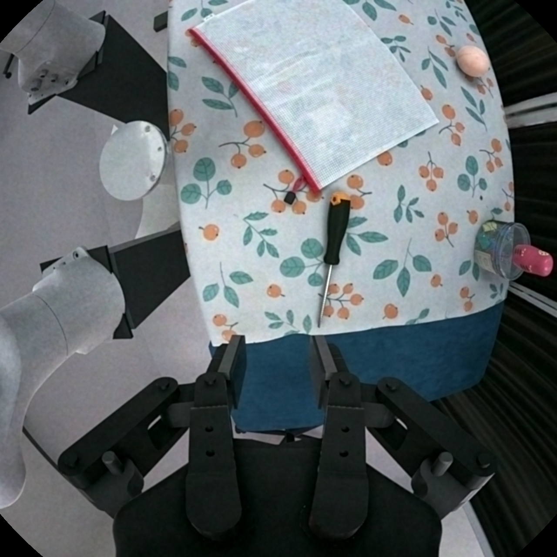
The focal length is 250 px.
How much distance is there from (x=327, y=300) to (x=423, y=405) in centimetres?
30.3

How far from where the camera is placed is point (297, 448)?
0.203ft

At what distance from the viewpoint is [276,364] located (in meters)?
0.411

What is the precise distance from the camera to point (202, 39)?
239 millimetres

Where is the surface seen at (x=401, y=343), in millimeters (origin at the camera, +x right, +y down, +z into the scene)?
(221, 116, 403)

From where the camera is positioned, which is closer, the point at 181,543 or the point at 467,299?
the point at 181,543

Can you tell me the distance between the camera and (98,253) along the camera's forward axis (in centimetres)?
34.3

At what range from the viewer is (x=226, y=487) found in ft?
0.136

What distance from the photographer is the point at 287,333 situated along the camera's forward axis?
38.9 centimetres

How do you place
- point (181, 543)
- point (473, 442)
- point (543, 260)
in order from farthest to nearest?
point (543, 260) → point (473, 442) → point (181, 543)

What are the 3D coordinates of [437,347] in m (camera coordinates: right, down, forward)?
(0.310, 0.133, 0.409)

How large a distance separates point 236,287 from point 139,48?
2.041ft

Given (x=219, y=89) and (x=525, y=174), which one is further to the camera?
(x=525, y=174)

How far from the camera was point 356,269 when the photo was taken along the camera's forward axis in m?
0.360

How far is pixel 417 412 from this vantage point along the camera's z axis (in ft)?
0.227

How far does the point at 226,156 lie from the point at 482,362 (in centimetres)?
66.8

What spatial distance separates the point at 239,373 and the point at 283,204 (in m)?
0.264

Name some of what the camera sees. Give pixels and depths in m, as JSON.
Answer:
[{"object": "peach ball", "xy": [463, 63], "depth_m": 0.225}, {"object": "clear plastic jar", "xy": [483, 258], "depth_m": 0.326}, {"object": "pink nesting doll", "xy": [543, 260], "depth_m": 0.215}, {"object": "black screwdriver", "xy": [340, 216], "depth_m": 0.308}, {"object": "white pouch", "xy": [340, 91], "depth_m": 0.278}]
